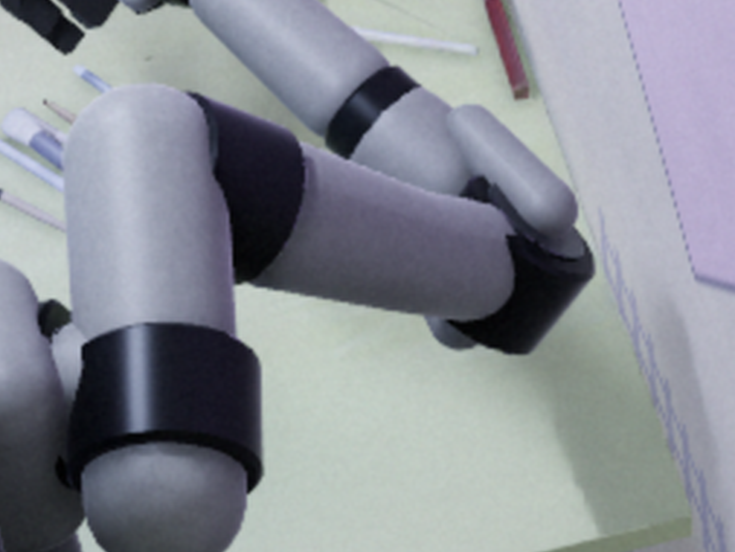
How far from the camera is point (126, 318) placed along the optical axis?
1.524 metres

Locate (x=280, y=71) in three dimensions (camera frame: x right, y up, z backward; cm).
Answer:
(-5.0, 11.9, -182.7)

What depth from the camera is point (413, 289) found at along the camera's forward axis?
1685mm

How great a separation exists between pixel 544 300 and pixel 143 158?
0.947 ft

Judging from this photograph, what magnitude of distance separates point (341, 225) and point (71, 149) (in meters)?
0.149

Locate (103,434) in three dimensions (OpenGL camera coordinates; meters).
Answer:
(-0.125, -0.075, -1.497)

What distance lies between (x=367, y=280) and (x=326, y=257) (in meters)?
0.037

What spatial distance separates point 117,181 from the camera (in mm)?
1555

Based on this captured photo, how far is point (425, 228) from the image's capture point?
1679mm

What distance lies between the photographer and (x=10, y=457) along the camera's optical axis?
4.954 feet

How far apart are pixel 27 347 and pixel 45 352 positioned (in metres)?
0.011

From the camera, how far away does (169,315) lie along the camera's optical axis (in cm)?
152.4

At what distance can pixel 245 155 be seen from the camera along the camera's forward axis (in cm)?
159.1

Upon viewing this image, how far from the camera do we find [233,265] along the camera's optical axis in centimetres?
161.1

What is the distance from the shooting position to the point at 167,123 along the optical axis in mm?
1570

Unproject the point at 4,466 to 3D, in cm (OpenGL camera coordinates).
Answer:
(-17.4, -9.1, -151.4)
